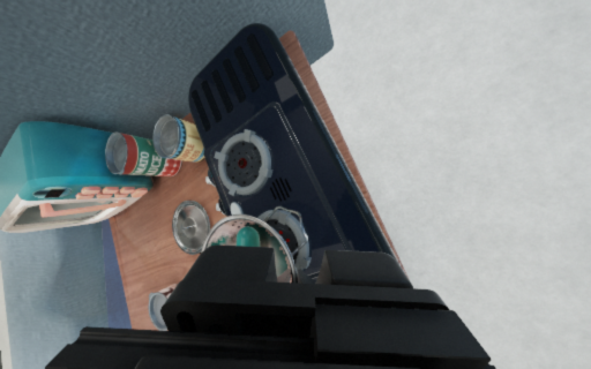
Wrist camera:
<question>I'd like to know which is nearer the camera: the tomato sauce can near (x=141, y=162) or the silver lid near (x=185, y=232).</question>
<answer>The tomato sauce can.</answer>
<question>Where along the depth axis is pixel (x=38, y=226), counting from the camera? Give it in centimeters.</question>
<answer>33 centimeters.</answer>
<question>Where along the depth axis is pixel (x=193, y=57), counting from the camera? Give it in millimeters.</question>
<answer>259 millimeters.</answer>
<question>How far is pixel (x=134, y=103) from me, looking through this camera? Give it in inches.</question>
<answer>11 inches.</answer>
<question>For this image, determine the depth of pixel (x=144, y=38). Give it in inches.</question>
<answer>9 inches.</answer>
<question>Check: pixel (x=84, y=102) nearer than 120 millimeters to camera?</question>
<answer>No.</answer>
